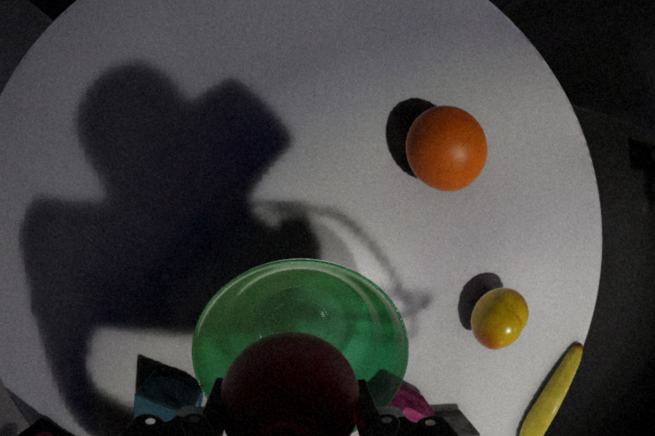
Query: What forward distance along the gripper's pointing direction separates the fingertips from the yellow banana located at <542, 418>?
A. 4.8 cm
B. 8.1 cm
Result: B.
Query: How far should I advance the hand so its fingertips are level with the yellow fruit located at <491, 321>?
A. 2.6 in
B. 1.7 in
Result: A.
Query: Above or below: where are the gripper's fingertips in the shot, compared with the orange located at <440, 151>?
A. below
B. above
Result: A.
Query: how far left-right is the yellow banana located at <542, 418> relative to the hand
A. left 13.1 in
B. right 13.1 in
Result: B.
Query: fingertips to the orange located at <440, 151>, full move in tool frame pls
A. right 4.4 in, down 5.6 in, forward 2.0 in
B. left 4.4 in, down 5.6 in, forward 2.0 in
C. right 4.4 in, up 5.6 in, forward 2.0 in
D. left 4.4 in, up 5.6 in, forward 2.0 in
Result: C.
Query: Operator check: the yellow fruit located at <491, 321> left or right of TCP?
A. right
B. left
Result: A.
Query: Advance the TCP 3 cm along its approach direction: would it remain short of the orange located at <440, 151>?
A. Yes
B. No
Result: A.
